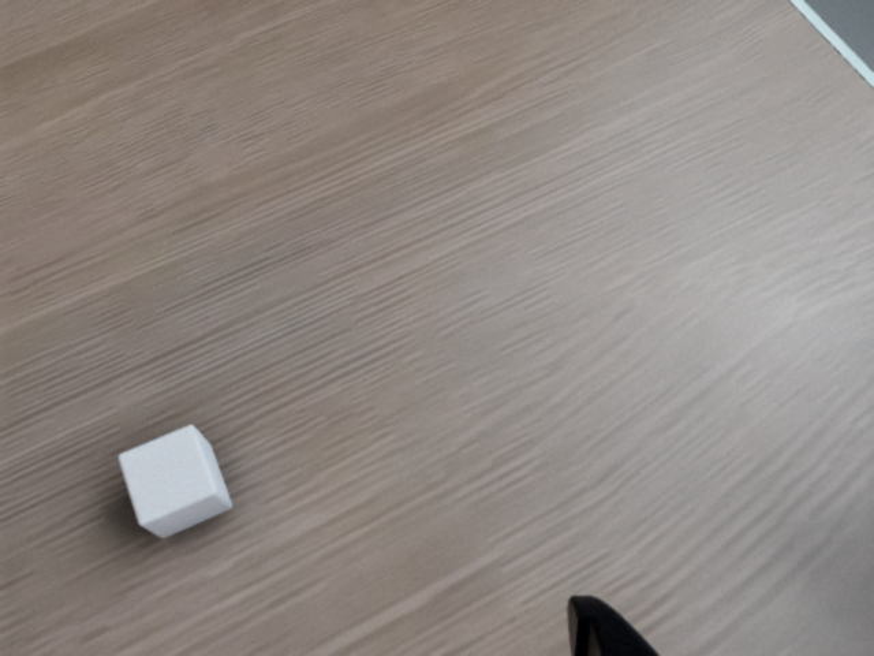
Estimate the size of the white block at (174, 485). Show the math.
True span ≈ 2.6 cm
Opposite edges: (155, 438), (192, 526)
Span in the image = √((192 − 155)² + (526 − 438)²) = 95 px
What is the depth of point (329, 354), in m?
0.241
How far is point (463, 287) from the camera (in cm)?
25.0
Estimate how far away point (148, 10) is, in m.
0.293
